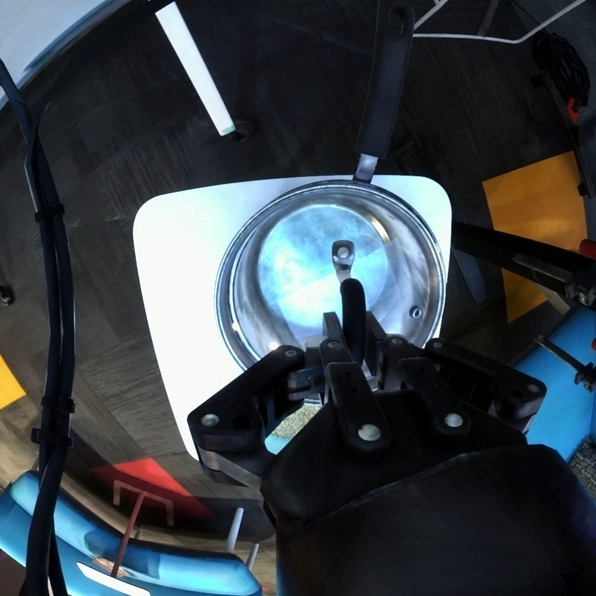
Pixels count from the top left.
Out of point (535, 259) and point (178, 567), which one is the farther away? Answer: Point (178, 567)
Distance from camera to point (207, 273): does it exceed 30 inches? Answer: Nope
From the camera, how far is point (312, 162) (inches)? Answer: 33.1 inches
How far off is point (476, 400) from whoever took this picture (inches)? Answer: 4.3 inches
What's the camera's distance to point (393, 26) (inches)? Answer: 26.4 inches
